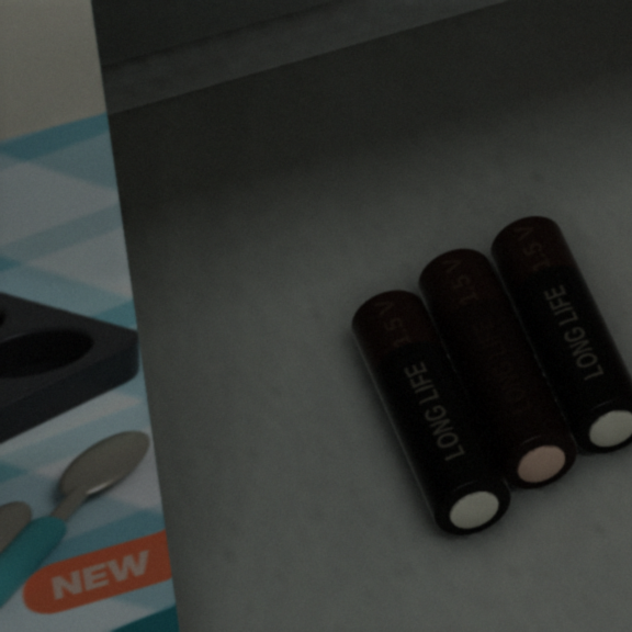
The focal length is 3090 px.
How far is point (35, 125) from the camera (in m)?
0.396
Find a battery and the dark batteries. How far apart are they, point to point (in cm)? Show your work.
Battery: at (470, 475), depth ≈ 52.7 cm
Dark batteries: at (576, 330), depth ≈ 55.0 cm
Gap in the image plane ≈ 3.1 cm
Depth gap = 55.0 - 52.7 = 2.3 cm
Distance = sqrt(gap in the image plane^2 + depth gap^2) = sqrt(3.1^2 + 2.3^2) = 3.9 cm
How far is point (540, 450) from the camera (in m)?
0.534
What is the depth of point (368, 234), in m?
0.589
